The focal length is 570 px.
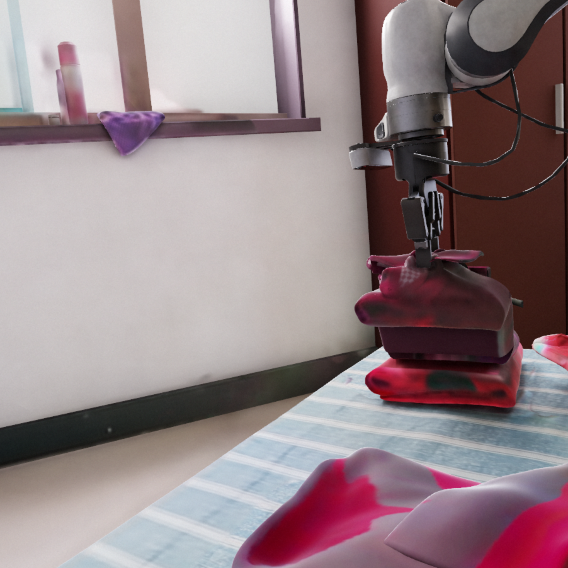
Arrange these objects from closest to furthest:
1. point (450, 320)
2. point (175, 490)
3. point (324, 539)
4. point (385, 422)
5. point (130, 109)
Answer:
point (324, 539), point (175, 490), point (450, 320), point (385, 422), point (130, 109)

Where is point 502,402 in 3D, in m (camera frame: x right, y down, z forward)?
(0.321, 0.173, 0.849)

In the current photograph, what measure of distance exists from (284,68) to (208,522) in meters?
1.896

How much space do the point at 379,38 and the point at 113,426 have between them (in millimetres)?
1637

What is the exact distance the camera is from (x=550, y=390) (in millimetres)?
917

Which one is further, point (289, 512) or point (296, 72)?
point (296, 72)

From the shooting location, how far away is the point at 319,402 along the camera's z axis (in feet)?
3.148

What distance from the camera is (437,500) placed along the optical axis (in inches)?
20.86

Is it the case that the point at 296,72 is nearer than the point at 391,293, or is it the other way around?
the point at 391,293

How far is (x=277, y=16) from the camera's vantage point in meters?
2.173

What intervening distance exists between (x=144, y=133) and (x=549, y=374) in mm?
1415

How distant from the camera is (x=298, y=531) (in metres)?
0.559

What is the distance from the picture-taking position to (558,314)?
78.99 inches

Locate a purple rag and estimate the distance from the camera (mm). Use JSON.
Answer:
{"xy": [137, 130], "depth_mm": 1842}

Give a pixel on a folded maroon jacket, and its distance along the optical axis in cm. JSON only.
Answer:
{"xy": [407, 311], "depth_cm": 82.0}

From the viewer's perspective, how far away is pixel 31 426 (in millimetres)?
1854

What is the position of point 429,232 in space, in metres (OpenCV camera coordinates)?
(0.202, -0.073, 0.791)

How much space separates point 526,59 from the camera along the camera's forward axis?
1.799 metres

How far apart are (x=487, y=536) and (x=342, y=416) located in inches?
16.84
